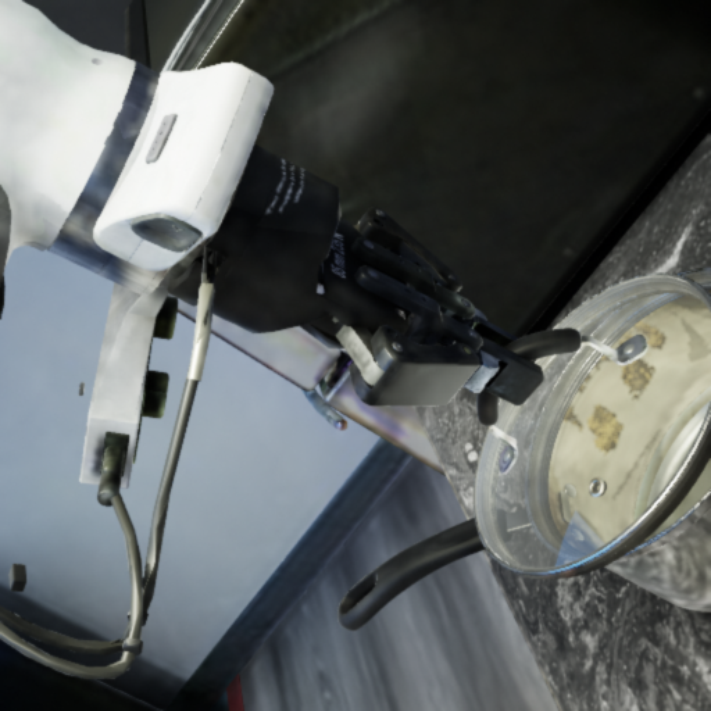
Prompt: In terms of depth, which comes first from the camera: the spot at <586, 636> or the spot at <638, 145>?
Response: the spot at <586, 636>

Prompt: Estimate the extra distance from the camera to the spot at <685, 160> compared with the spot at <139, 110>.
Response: 458 mm

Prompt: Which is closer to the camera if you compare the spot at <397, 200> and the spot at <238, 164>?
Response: the spot at <238, 164>

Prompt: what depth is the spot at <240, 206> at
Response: 508 mm

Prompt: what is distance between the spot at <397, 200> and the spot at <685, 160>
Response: 223 mm

